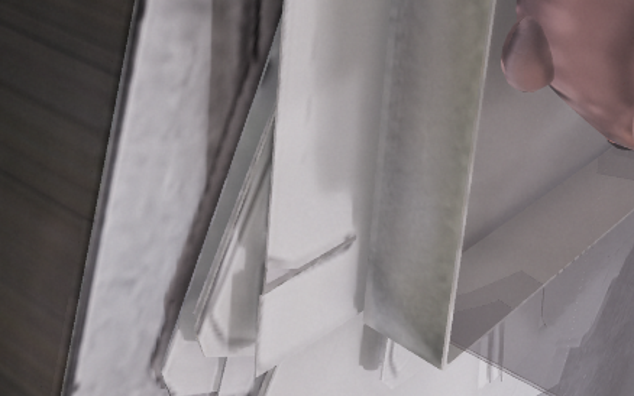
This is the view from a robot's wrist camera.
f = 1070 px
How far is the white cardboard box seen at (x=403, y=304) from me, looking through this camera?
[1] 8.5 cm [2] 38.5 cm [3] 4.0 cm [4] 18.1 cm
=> 4
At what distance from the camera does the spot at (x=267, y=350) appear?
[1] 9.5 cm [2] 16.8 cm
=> 2
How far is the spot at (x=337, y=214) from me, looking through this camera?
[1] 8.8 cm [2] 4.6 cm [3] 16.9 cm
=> 3
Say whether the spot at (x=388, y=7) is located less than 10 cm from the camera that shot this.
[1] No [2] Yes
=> 1
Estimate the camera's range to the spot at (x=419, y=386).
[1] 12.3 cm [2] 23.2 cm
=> 2
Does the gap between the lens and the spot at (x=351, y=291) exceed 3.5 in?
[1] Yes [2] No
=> 1
